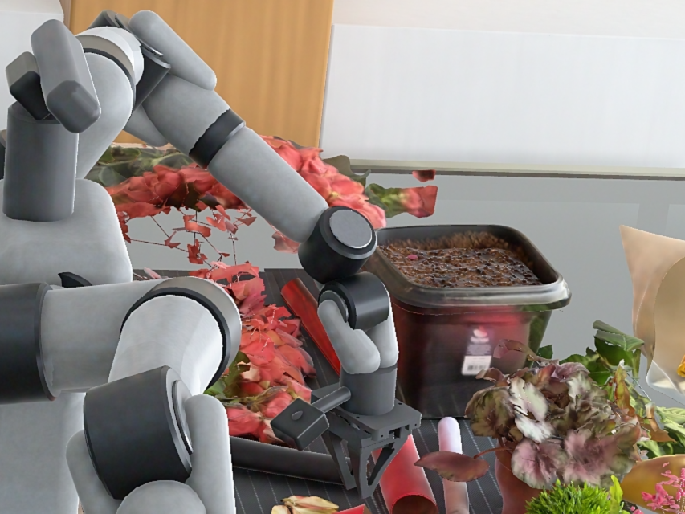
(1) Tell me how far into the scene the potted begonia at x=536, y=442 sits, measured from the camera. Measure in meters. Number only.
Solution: 2.80
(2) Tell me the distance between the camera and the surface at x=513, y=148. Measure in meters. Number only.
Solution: 4.04
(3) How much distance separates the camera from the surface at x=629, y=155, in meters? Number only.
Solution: 4.09
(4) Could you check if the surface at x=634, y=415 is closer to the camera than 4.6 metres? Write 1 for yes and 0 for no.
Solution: 1
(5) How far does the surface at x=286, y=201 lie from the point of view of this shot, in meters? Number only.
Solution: 2.60
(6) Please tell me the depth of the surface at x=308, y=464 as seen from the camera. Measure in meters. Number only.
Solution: 2.90
